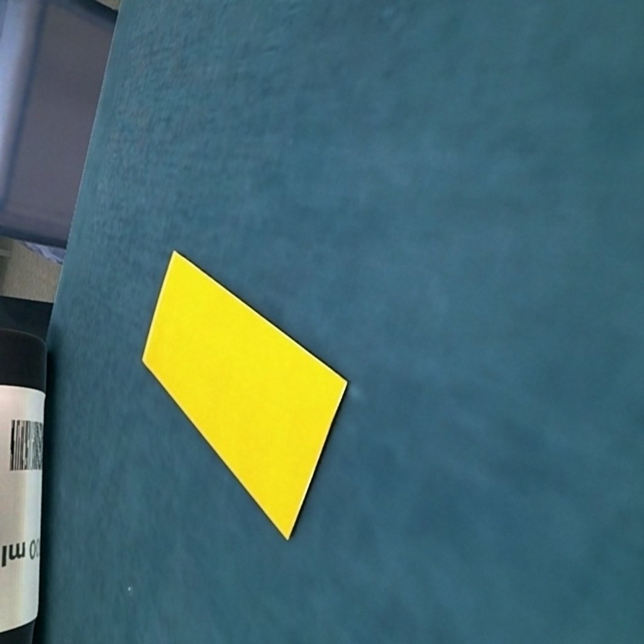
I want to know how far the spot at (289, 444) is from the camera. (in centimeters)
approximately 15 cm
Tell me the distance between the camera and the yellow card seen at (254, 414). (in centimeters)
approximately 16 cm
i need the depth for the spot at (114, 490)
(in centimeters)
approximately 22 cm
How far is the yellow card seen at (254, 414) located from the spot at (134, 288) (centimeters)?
approximately 10 cm
